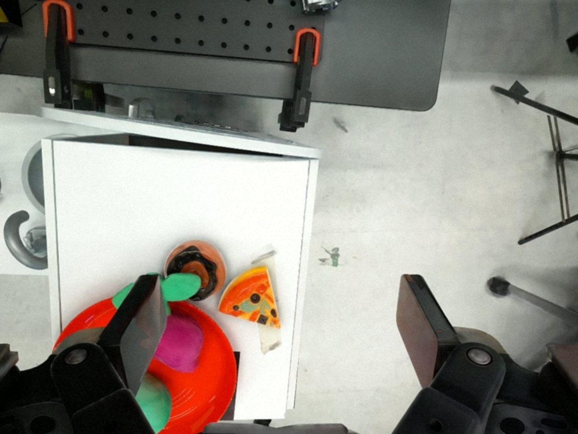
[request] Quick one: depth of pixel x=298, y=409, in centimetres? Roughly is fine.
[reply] 142 centimetres.
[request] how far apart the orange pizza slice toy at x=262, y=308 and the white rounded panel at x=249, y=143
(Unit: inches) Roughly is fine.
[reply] 7 inches.
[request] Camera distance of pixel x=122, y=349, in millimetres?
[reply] 105 millimetres.
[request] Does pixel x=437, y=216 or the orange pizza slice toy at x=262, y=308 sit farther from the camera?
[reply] Pixel x=437, y=216.
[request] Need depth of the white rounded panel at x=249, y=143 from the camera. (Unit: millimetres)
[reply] 329 millimetres.
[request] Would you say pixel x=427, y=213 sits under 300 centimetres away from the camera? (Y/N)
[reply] Y.
